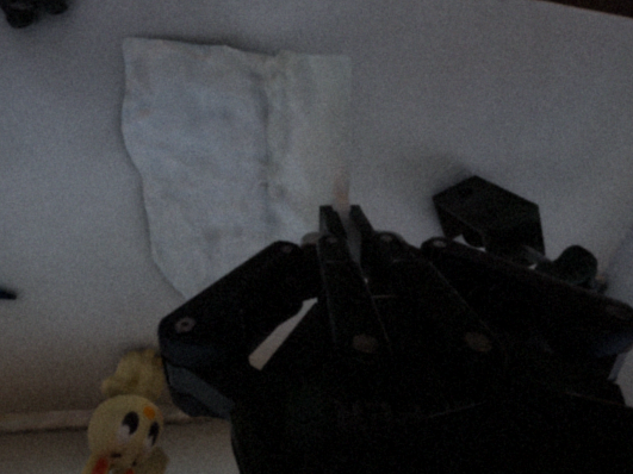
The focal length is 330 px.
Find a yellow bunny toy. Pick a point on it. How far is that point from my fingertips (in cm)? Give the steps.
Where the fingertips would meet: pixel (338, 223), depth ≈ 17.3 cm
Yellow bunny toy: pixel (124, 447), depth ≈ 25.3 cm
Ahead = object depth - fingertip depth = 25.3 - 17.3 = 8.0 cm
Right of the fingertips ≈ -15.2 cm
Down from the fingertips ≈ 17.9 cm
Distance = sqrt(ahead^2 + right^2 + down^2) = sqrt(8.0^2 + (-15.2)^2 + 17.9^2) = 24.8 cm
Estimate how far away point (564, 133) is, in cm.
30.6
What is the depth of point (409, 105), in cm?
27.4
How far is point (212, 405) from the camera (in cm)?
8.1
